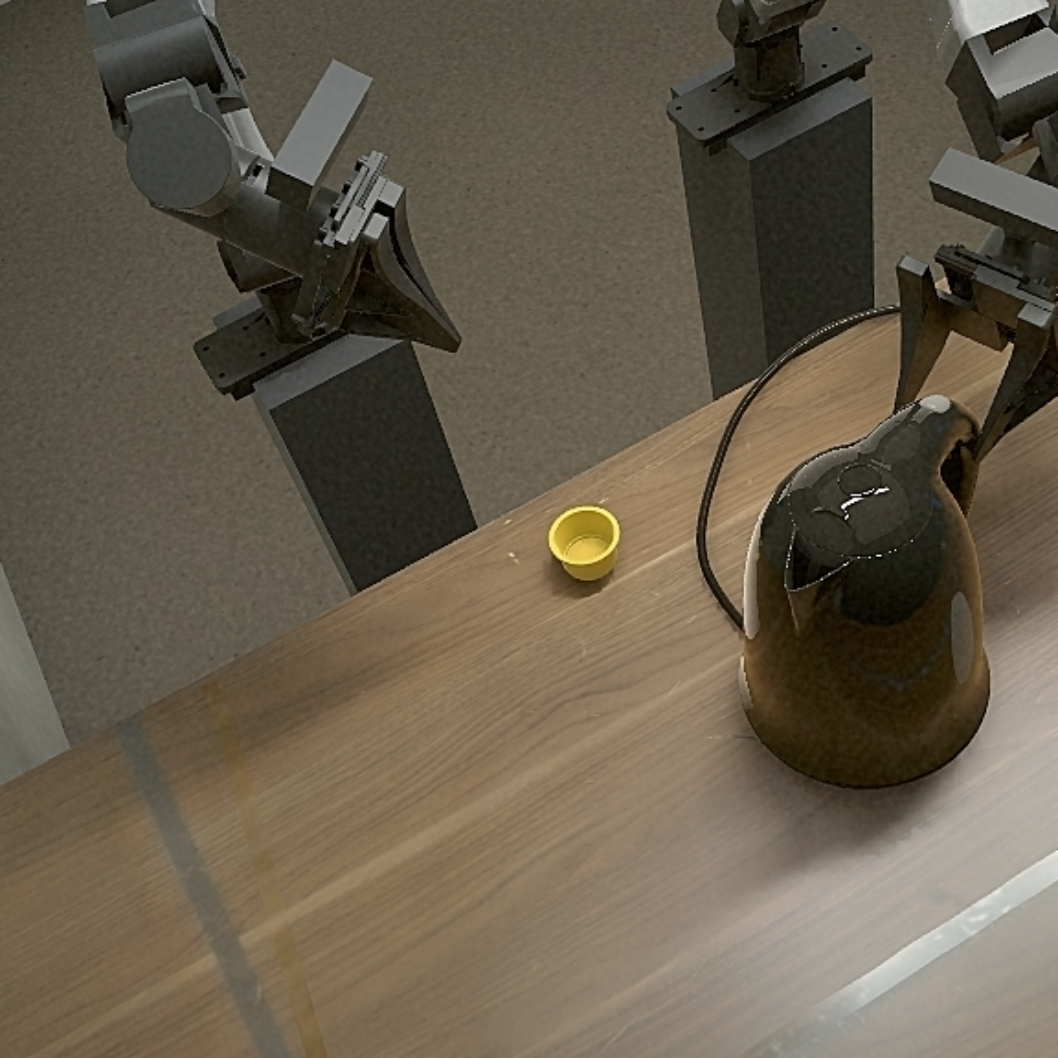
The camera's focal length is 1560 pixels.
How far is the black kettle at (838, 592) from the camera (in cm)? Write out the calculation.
Real size ~ 14.7 cm
Edges: (744, 596), (980, 587)
Size in the image = sqrt((980 - 744)**2 + (596 - 587)**2) = 236 px
Depth = focal length * real size / size in the image = 1560 * 14.7 / 236 = 97.2 cm
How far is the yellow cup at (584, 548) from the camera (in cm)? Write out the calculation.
Real size ~ 5.7 cm
Edges: (584, 506), (584, 579)
Size in the image = 579 - 506 = 73 px
Depth = focal length * real size / size in the image = 1560 * 5.7 / 73 = 121.8 cm
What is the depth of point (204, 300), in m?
2.746
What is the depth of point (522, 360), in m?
2.546
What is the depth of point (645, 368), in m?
2.496
